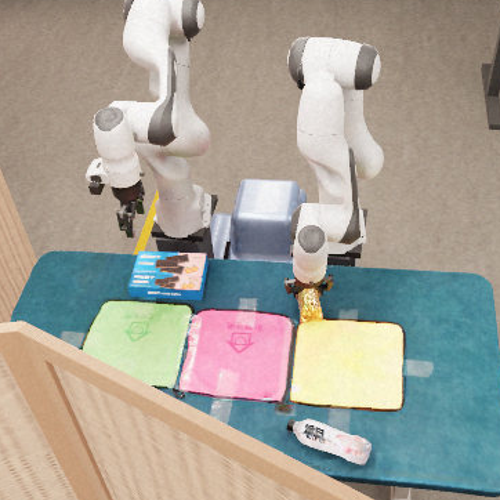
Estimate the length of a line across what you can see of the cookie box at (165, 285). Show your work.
Actual size ≈ 22.2 cm
Edge pixels: (128, 284), (203, 288)
Size in pixels = √((203 - 128)² + (288 - 284)²) = 75 px
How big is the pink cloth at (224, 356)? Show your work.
Actual size ≈ 28.7 cm
Edge pixels: (183, 353), (287, 361)
Size in pixels = √((287 - 183)² + (361 - 353)²) = 104 px
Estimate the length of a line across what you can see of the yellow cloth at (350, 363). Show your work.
Actual size ≈ 28.9 cm
Edge pixels: (294, 360), (401, 367)
Size in pixels = √((401 - 294)² + (367 - 360)²) = 107 px
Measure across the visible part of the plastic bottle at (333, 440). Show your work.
Actual size ≈ 19.6 cm
Edge pixels: (293, 426), (368, 453)
Size in pixels = √((368 - 293)² + (453 - 426)²) = 80 px
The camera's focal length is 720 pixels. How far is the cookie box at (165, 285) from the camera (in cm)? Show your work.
Distance from the camera = focal length · actual size / size in pixels = 720 · 22.2 / 75 = 213.1 cm
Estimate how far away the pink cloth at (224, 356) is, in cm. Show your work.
Distance from the camera = focal length · actual size / size in pixels = 720 · 28.7 / 104 = 198.7 cm
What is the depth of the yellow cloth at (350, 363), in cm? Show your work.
Distance from the camera = focal length · actual size / size in pixels = 720 · 28.9 / 107 = 194.5 cm
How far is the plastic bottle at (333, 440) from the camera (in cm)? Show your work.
Distance from the camera = focal length · actual size / size in pixels = 720 · 19.6 / 80 = 176.4 cm
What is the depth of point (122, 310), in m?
2.104
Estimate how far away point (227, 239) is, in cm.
279.8
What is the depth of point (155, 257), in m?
2.182
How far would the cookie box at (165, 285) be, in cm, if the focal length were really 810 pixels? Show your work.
Distance from the camera = focal length · actual size / size in pixels = 810 · 22.2 / 75 = 239.8 cm
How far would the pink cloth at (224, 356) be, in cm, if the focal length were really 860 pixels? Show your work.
Distance from the camera = focal length · actual size / size in pixels = 860 · 28.7 / 104 = 237.3 cm
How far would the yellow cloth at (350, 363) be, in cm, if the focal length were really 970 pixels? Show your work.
Distance from the camera = focal length · actual size / size in pixels = 970 · 28.9 / 107 = 262.0 cm
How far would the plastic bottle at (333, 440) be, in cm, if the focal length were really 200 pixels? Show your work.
Distance from the camera = focal length · actual size / size in pixels = 200 · 19.6 / 80 = 49.0 cm
